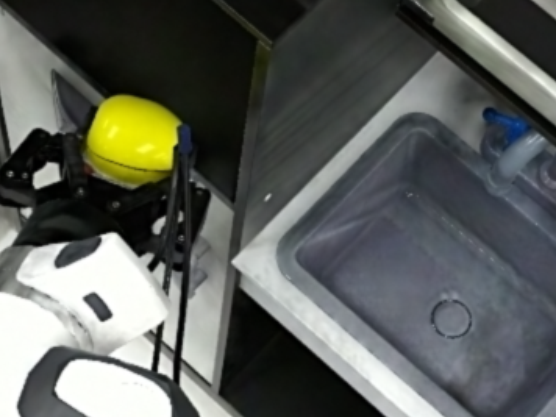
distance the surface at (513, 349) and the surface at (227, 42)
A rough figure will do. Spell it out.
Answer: one foot
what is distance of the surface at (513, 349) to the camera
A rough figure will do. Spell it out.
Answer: five feet
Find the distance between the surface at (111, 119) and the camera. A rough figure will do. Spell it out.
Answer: four feet
